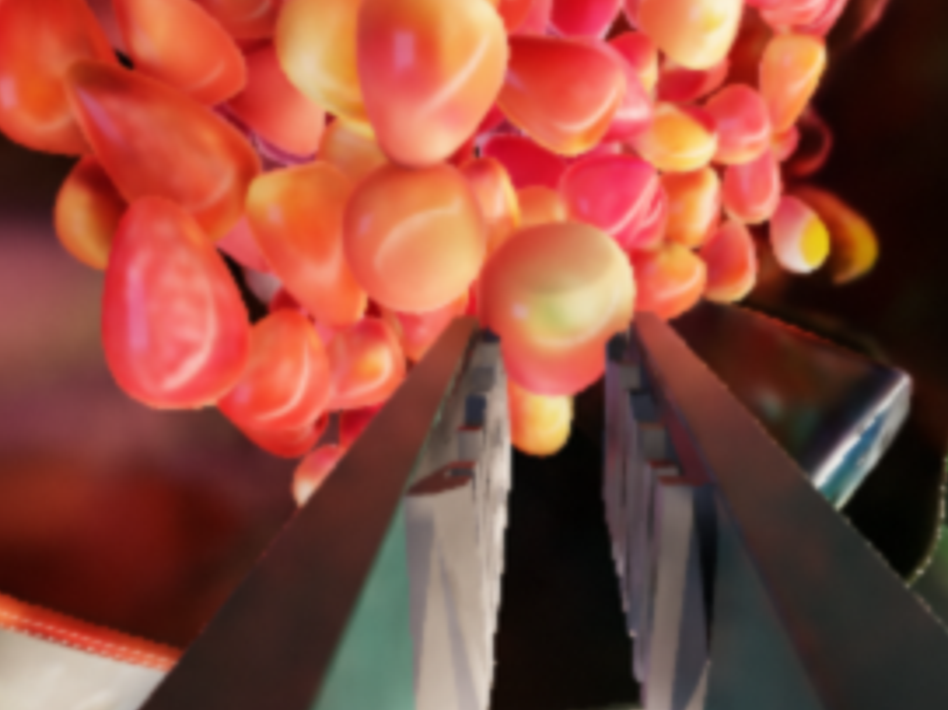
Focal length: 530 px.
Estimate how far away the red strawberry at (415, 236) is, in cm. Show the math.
Physical size ≈ 2.4 cm
Edge pixels: (342, 236), (486, 236)
Apparent size = 486 - 342 = 144 px
Depth = focal length · physical size / apparent size = 530 · 2.4 / 144 = 8.8 cm
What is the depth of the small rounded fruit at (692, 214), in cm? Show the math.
Physical size ≈ 2.2 cm
Edge pixels: (687, 171), (697, 244)
Apparent size = √((697 - 687)² + (244 - 171)²) = 74 px
Depth = focal length · physical size / apparent size = 530 · 2.2 / 74 = 15.8 cm
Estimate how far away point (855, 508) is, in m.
0.170
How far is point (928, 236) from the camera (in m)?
0.175
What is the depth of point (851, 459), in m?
0.158
